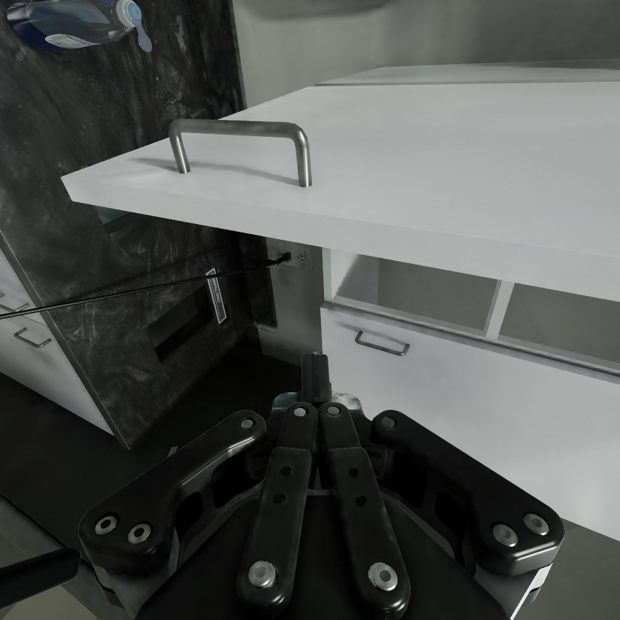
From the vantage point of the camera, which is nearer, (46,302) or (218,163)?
(218,163)

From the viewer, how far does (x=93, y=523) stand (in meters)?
0.09

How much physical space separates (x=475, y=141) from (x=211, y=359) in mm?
1113

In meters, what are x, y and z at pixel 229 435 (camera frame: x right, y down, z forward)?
(-0.027, 0.041, 0.122)

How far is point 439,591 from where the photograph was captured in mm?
82

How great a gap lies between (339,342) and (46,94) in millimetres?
711

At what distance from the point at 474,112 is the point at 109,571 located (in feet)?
1.29

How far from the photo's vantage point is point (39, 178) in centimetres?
66.8

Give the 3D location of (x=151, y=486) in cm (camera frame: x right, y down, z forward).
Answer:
(-4.5, 5.0, 10.4)

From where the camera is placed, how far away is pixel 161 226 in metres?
0.93

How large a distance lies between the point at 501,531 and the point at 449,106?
37.9 centimetres

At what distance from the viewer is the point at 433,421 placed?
31.49 inches

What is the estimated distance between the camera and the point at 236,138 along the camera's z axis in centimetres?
32.3

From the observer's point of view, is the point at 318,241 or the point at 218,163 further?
the point at 218,163

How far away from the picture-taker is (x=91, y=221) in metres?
0.77

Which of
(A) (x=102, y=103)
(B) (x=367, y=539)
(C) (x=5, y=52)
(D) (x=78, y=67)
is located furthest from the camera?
(A) (x=102, y=103)

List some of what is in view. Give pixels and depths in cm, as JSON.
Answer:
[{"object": "dish soap bottle", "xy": [88, 18], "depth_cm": 51.9}, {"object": "cabinet door", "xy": [412, 145], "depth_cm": 26.6}]

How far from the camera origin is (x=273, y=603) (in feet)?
0.25
